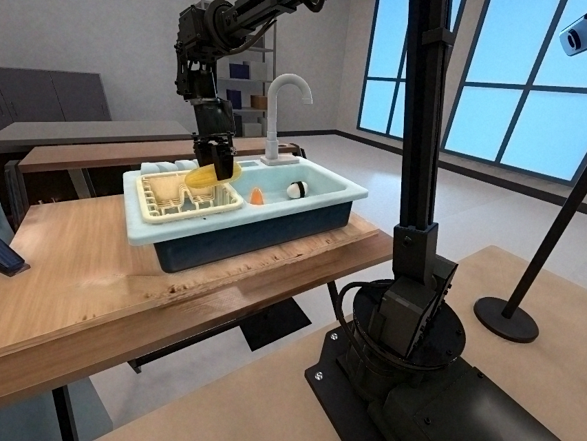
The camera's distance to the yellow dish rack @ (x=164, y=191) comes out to 48.1cm.
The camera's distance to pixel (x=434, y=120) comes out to 17.2cm.
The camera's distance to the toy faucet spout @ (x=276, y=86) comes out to 54.2cm.
